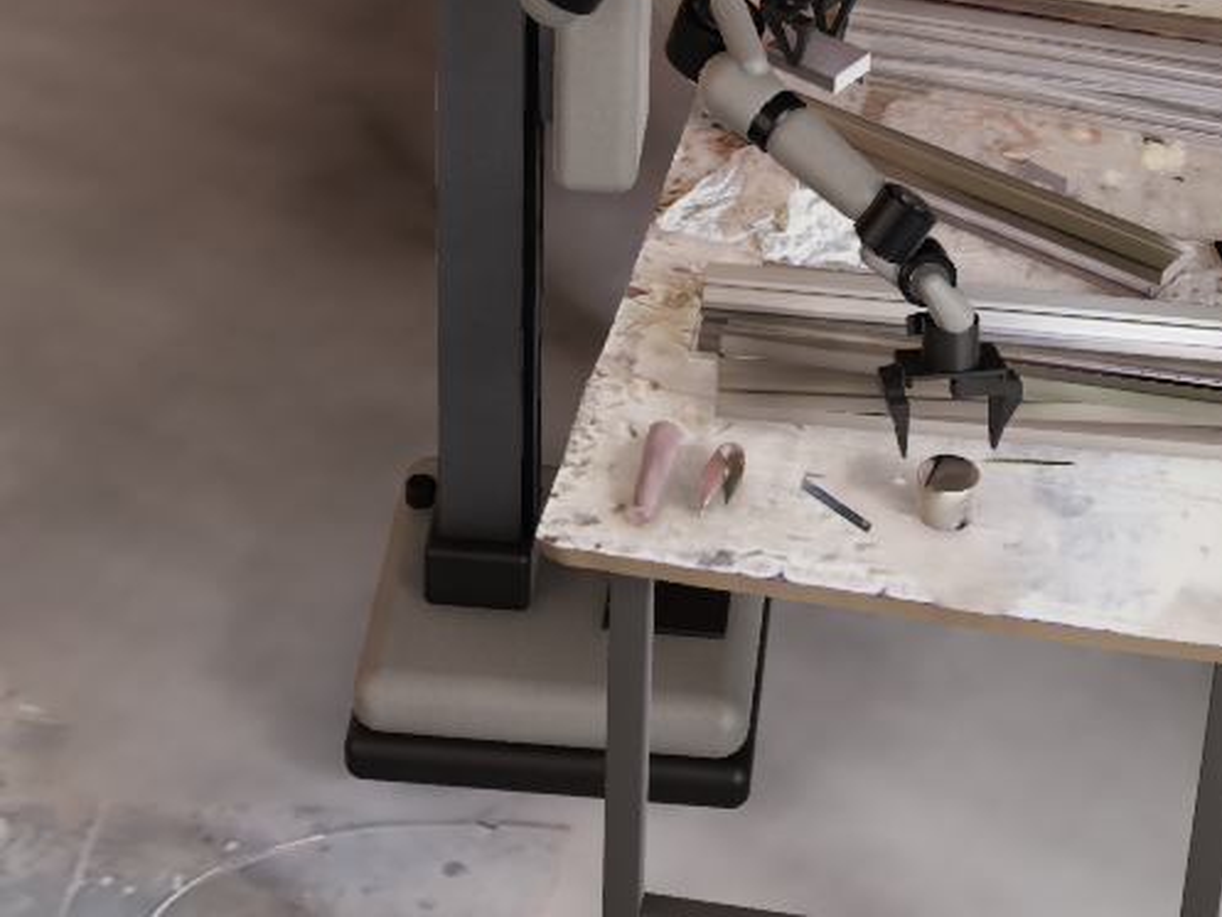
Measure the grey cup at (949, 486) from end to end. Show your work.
Physical span ≈ 8.1 cm
Opposite edges: (949, 454), (949, 531)
Apparent span = 531 − 454 = 77 px
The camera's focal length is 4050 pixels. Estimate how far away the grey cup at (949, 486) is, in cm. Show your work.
Depth = focal length × physical span / apparent span = 4050 × 8.1 / 77 = 426.0 cm
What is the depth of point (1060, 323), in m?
4.302
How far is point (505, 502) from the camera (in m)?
4.834
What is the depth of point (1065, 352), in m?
4.288
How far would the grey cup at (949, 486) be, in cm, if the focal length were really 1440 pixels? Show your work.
Depth = focal length × physical span / apparent span = 1440 × 8.1 / 77 = 151.5 cm
